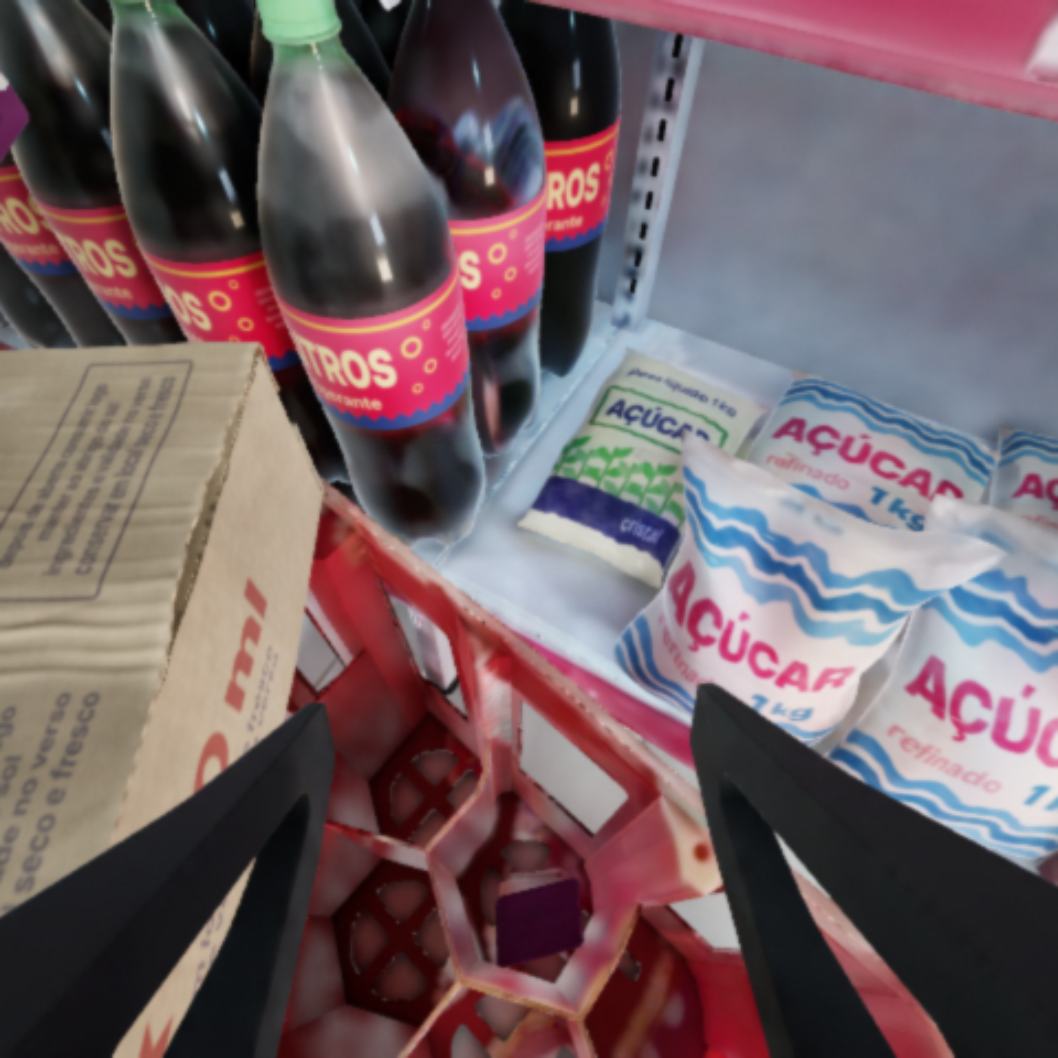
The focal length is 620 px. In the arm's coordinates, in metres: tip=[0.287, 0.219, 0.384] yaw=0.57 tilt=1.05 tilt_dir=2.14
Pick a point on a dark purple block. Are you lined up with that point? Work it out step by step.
Dark purple block: pixel (547, 924)
Going straight down, the gripper lands at: (512, 883)
Offset right in the image ~ 0.022 m
Offset up in the image ~ -0.027 m
Image right, in the arm's axes = (cos(yaw), sin(yaw)) = (cos(0.57), sin(0.57)) = (0.842, 0.540)
Image up, in the arm's axes = (-sin(yaw), cos(yaw)) = (-0.540, 0.842)
Move = offset right * image right + offset up * image up = 0.022 * (0.842, 0.540) + (-0.027) * (-0.540, 0.842) = (0.033, -0.011) m
Goal = tip + move = (0.287, 0.219) + (0.033, -0.011) = (0.320, 0.208) m
Length of the move = sqrt(0.033**2 + (-0.011)**2) = 0.035 m
Lined up (within 0.02 m)? 0.035 >= 0.02, so no
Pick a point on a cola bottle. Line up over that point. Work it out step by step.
Cola bottle: pixel (411, 364)
Going straight down, the gripper lands at: (512, 883)
Offset right in the image ~ -0.048 m
Offset up in the image ~ 0.223 m
Image right, in the arm's axes = (cos(yaw), sin(yaw)) = (cos(0.57), sin(0.57)) = (0.842, 0.540)
Image up, in the arm's axes = (-sin(yaw), cos(yaw)) = (-0.540, 0.842)
Move = offset right * image right + offset up * image up = -0.048 * (0.842, 0.540) + 0.223 * (-0.540, 0.842) = (-0.161, 0.162) m
Goal = tip + move = (0.287, 0.219) + (-0.161, 0.162) = (0.126, 0.381) m
Length of the move = sqrt((-0.161)**2 + 0.162**2) = 0.228 m
Lined up already (within 0.02 m)? 0.228 >= 0.02, so no
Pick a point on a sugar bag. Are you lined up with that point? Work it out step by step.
Sugar bag: pixel (635, 444)
Going straight down, the gripper lands at: (512, 883)
Offset right in the image ~ 0.103 m
Offset up in the image ~ 0.289 m
Image right, in the arm's axes = (cos(yaw), sin(yaw)) = (cos(0.57), sin(0.57)) = (0.842, 0.540)
Image up, in the arm's axes = (-sin(yaw), cos(yaw)) = (-0.540, 0.842)
Move = offset right * image right + offset up * image up = 0.103 * (0.842, 0.540) + 0.289 * (-0.540, 0.842) = (-0.069, 0.299) m
Goal = tip + move = (0.287, 0.219) + (-0.069, 0.299) = (0.218, 0.518) m
Length of the move = sqrt((-0.069)**2 + 0.299**2) = 0.307 m
Lined up (within 0.02 m)? 0.307 >= 0.02, so no
